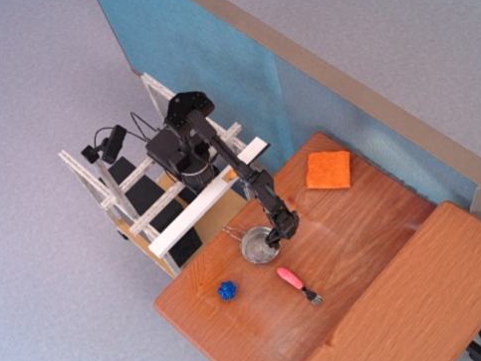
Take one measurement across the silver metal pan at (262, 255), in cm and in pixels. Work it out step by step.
True size ≈ 7.9 cm
Opposite edges: (249, 261), (250, 229)
Size in the image = √((250 - 249)² + (261 - 229)²) = 32 px
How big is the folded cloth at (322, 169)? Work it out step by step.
True size ≈ 10.9 cm
Opposite edges: (306, 170), (349, 169)
Size in the image = √((349 - 306)² + (170 - 169)²) = 43 px
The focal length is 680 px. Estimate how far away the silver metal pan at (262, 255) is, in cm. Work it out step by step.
Distance = focal length · true size / size in the image = 680 · 7.9 / 32 = 167.9 cm
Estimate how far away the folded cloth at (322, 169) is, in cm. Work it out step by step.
Distance = focal length · true size / size in the image = 680 · 10.9 / 43 = 172.4 cm
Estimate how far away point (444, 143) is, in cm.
148.3
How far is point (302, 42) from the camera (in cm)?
277.9
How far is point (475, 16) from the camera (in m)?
2.659
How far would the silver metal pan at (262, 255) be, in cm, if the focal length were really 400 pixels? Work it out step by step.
Distance = focal length · true size / size in the image = 400 · 7.9 / 32 = 98.8 cm
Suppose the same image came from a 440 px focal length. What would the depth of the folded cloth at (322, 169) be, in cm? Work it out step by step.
Distance = focal length · true size / size in the image = 440 · 10.9 / 43 = 111.5 cm
